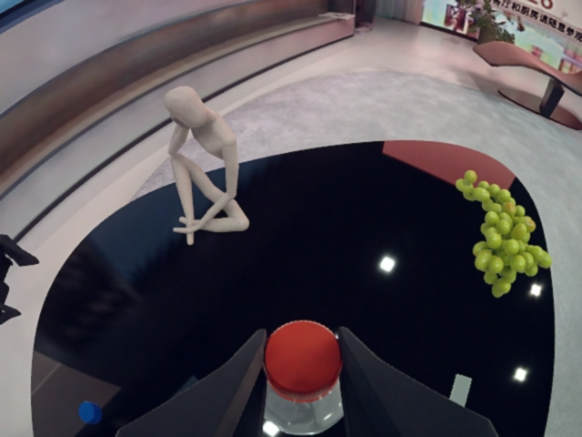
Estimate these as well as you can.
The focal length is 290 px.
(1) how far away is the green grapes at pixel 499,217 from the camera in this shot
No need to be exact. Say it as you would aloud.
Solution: thirteen inches
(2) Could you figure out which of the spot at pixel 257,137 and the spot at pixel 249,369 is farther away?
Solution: the spot at pixel 257,137
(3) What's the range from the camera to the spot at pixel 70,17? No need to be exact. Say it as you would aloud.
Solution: twenty-nine inches
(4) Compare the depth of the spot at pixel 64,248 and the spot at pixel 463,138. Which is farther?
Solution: the spot at pixel 463,138
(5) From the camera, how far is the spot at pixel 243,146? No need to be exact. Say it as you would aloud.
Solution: forty-nine inches
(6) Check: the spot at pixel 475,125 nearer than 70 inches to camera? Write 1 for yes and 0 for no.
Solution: 1
